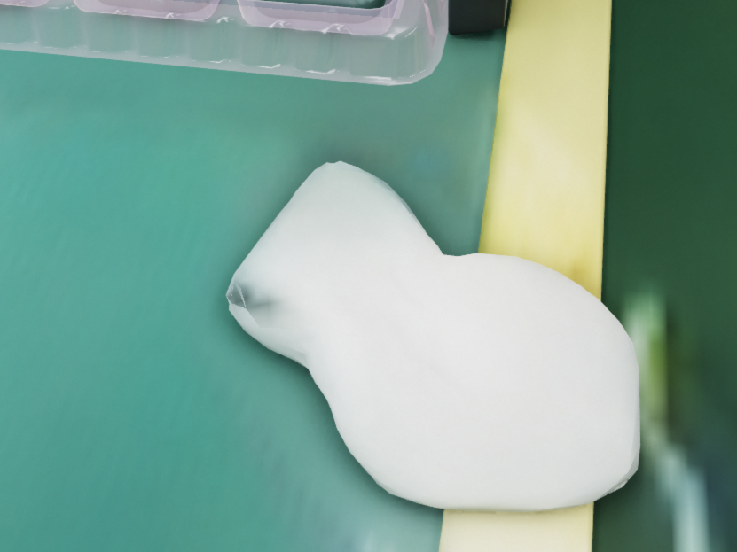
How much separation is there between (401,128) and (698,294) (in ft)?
0.321

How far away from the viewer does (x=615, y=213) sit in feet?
0.927

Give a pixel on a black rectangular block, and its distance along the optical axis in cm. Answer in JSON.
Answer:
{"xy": [482, 3], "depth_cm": 30.2}

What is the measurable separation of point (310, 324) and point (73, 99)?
13.3cm

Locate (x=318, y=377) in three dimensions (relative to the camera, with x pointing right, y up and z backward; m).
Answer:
(-0.012, -0.024, -0.228)

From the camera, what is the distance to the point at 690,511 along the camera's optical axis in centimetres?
22.8

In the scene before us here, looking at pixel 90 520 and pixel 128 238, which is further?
pixel 128 238

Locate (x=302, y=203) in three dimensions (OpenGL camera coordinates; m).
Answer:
(-0.017, 0.019, -0.257)

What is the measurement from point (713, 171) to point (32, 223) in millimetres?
201

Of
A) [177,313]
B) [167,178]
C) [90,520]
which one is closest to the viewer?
[90,520]

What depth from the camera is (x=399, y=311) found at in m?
0.234

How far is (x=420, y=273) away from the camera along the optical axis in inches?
9.35

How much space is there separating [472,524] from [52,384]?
112 millimetres

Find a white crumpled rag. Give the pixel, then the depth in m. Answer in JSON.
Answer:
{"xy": [364, 307], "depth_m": 0.233}

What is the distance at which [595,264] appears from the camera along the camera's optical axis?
25.2cm

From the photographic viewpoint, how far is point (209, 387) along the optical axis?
24.2cm

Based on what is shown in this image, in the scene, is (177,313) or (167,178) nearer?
(177,313)

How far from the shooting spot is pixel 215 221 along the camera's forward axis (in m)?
0.275

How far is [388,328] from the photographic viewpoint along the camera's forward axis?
23.0 cm
